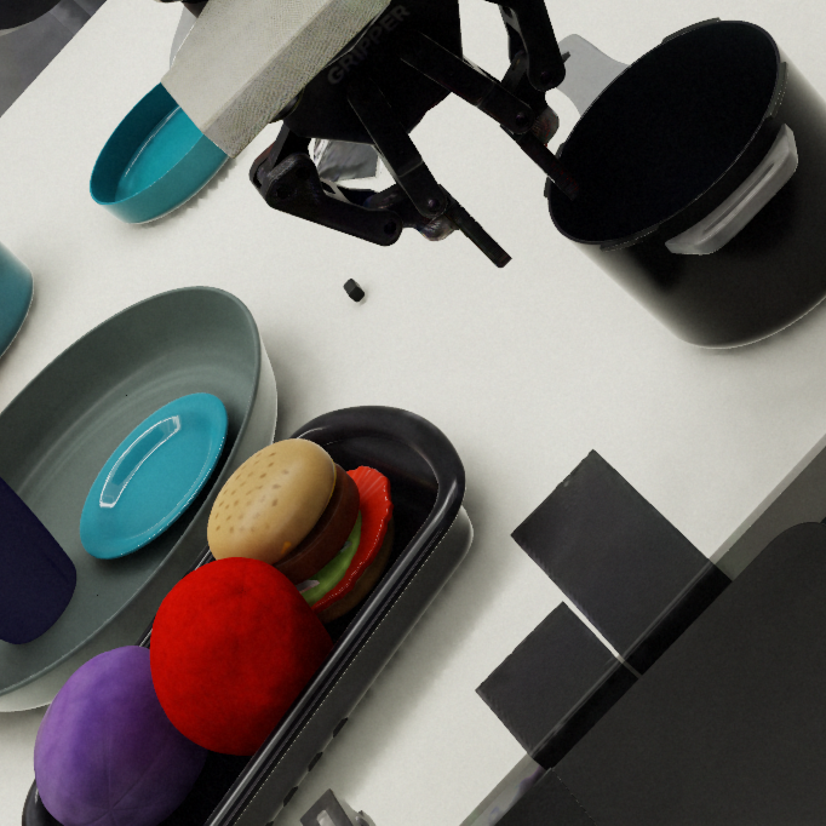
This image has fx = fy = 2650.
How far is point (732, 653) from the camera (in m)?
0.932
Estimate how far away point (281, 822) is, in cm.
108.8
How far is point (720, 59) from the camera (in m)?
1.086
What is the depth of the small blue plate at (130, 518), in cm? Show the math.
Real size ≈ 10.0 cm
Edges: (87, 552), (220, 400)
Apparent size = sqrt((220 - 87)^2 + (552 - 400)^2) = 202 px
Depth = focal length * real size / apparent size = 2650 * 10.0 / 202 = 131.2 cm
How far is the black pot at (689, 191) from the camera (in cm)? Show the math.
Real size ≈ 10.9 cm
Edges: (588, 257), (804, 75)
Apparent size = sqrt((804 - 588)^2 + (257 - 75)^2) = 282 px
Depth = focal length * real size / apparent size = 2650 * 10.9 / 282 = 102.4 cm
